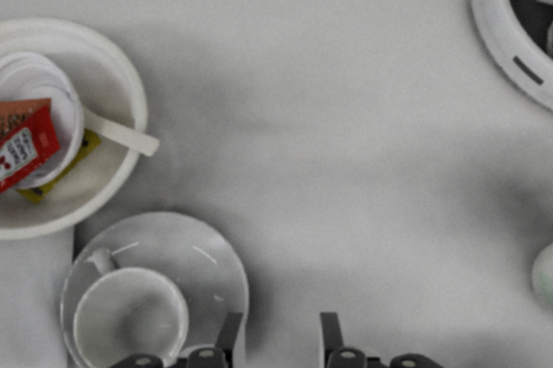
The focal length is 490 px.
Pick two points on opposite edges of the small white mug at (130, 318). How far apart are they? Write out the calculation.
Real span: about 6.5 cm
Edges: (79, 303), (186, 335)
Span in the image = sqrt((186 - 79)^2 + (335 - 303)^2) = 112 px
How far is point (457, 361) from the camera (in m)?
0.33
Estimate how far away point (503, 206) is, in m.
0.36
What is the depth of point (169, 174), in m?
0.36
